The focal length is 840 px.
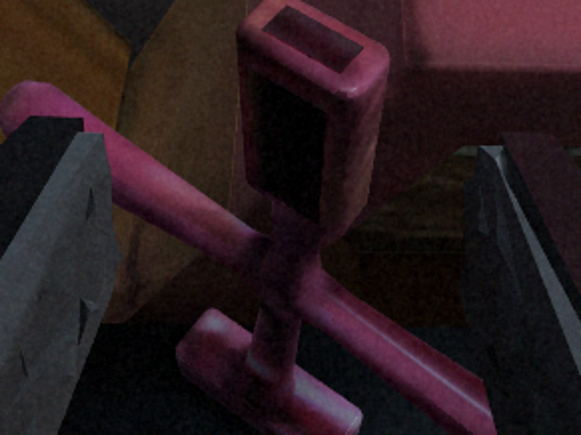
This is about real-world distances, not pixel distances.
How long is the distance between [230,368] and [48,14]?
111 millimetres

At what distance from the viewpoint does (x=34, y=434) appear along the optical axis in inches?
2.08

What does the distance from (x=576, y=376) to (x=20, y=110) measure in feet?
0.35

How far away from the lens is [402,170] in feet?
0.41

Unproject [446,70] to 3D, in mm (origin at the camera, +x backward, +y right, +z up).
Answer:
(-106, 20, 19)

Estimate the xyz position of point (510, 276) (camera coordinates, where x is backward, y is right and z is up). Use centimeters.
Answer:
(-5.6, 1.5, -0.4)

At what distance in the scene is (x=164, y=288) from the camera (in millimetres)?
164

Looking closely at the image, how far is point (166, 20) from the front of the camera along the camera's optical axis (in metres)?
0.23

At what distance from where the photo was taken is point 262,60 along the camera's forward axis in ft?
0.26

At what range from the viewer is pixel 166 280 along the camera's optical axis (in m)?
0.16

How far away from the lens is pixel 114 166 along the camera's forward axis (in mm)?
127

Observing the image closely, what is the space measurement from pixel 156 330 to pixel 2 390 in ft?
0.41

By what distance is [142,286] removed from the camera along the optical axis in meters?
0.17

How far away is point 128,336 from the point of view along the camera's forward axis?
17.1cm

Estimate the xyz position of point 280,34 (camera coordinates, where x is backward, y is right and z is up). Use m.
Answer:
(-0.079, -0.001, 0.018)
